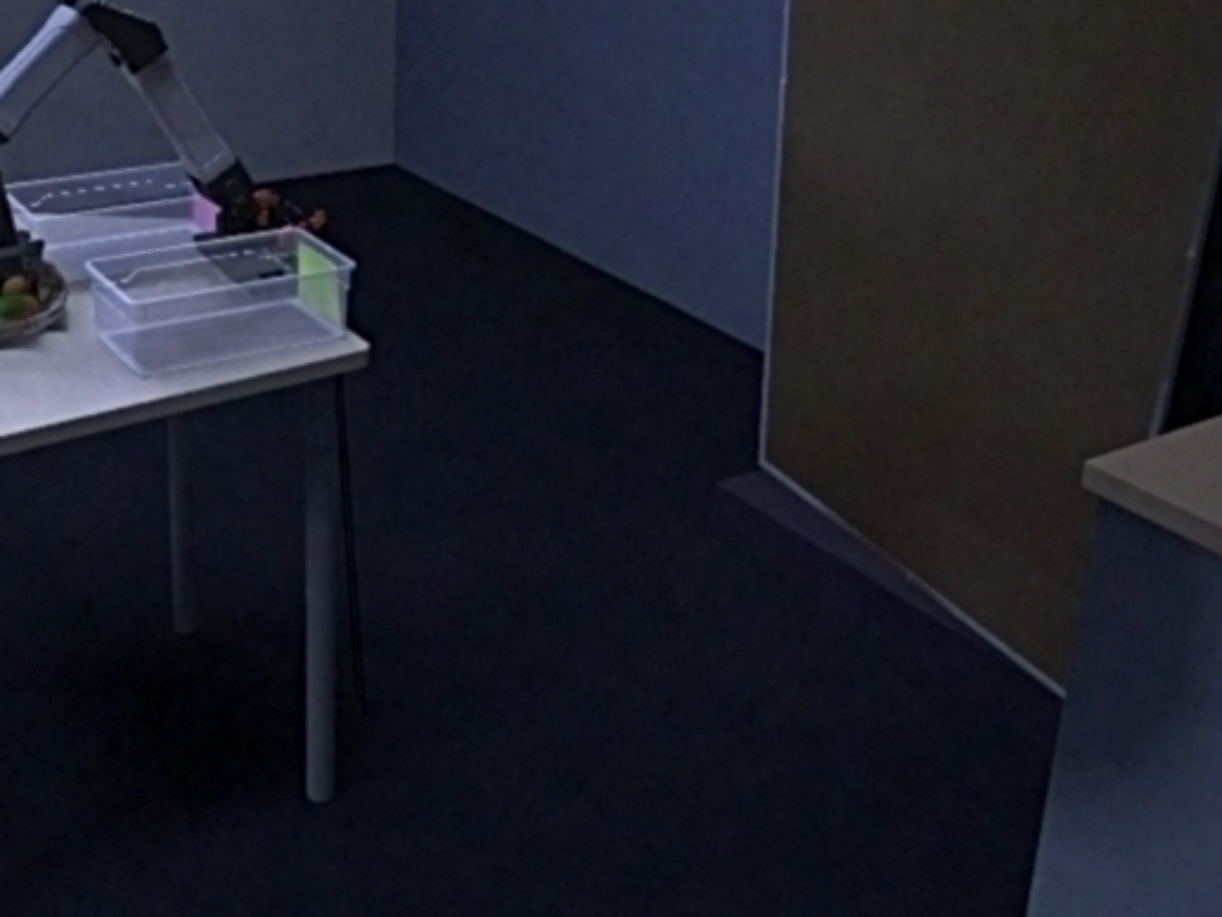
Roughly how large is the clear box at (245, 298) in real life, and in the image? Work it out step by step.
True span ~ 33.6 cm
Opposite edges: (97, 322), (350, 281)
Span in pixels = sqrt((350 - 97)**2 + (322 - 281)**2) = 256 px
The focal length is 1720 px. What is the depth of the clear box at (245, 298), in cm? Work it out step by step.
Depth = focal length * true span / span in pixels = 1720 * 33.6 / 256 = 225.8 cm
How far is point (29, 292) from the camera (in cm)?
237.2
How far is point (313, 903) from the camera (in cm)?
234.4
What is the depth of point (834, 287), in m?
3.111
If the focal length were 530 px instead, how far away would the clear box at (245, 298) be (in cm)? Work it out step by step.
Depth = focal length * true span / span in pixels = 530 * 33.6 / 256 = 69.6 cm
